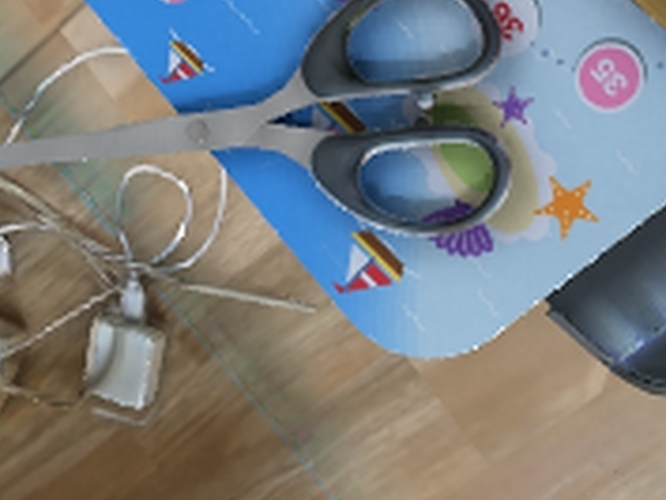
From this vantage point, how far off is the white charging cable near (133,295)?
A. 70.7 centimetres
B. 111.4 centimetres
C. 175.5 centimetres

A

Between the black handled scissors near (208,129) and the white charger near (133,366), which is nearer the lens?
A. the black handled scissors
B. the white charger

A

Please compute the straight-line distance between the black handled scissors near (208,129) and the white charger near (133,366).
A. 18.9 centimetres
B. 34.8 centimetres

B

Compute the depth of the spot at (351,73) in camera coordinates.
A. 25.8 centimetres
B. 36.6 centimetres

B

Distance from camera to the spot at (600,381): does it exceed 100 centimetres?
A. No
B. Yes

A

